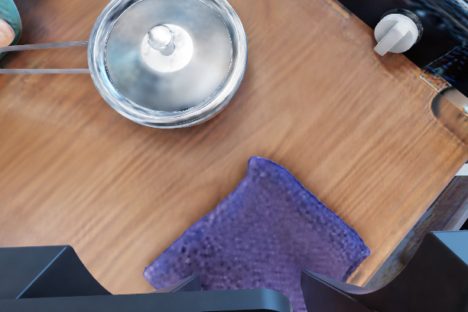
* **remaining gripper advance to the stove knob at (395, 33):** 3 inches
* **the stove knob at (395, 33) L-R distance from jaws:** right 4 inches
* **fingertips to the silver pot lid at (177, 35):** 6 inches
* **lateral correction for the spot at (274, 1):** right
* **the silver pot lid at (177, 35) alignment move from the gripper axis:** left 2 inches, up 5 inches
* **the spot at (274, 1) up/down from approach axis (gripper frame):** up 6 inches
